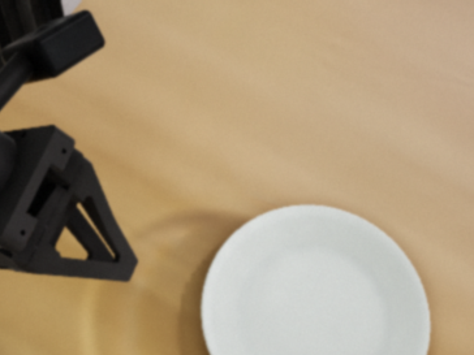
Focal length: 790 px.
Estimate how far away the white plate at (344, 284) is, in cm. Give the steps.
Physical span ≈ 15.1 cm
Edges: (202, 310), (428, 310)
Apparent span = 428 - 202 = 226 px
Distance = focal length × physical span / apparent span = 790 × 15.1 / 226 = 52.8 cm
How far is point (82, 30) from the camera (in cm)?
42.5
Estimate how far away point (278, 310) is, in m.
0.53
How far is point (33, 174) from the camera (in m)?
0.37
